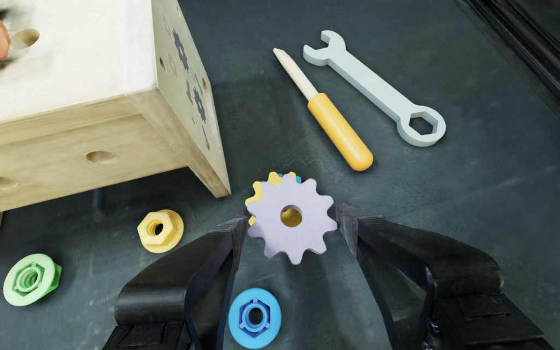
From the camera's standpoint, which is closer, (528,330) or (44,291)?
(528,330)

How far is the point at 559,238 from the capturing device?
184mm

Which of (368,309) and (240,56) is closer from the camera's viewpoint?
(368,309)

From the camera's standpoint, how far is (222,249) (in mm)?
106

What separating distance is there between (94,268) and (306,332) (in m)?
0.165

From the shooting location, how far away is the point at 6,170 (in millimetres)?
117

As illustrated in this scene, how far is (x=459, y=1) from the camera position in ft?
0.963

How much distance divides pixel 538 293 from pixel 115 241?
1.025 feet

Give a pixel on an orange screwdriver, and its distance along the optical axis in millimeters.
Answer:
(349,146), 200 millimeters

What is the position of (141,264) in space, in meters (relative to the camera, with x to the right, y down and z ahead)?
(-0.105, 0.068, 0.187)

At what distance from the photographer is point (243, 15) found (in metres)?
0.295

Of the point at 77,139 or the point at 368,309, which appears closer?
the point at 77,139

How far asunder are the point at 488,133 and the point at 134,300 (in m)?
0.284

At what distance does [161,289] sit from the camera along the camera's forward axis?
2.80 inches

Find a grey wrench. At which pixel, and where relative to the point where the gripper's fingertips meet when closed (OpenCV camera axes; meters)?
[385,98], offset (0.092, -0.095, 0.080)

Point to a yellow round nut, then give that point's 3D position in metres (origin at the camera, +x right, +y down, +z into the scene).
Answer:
[147, 240], at (-0.097, 0.048, 0.180)

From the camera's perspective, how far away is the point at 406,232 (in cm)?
9.5

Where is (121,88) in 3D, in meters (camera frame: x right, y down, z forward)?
(-0.058, -0.032, 0.090)

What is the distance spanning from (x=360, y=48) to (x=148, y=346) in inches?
11.75

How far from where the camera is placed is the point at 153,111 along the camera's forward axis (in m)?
0.099

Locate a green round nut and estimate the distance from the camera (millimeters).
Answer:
[31, 290], 172 millimeters

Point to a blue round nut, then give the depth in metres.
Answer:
(262, 299), 0.163 metres

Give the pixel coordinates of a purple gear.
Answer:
[265,213]
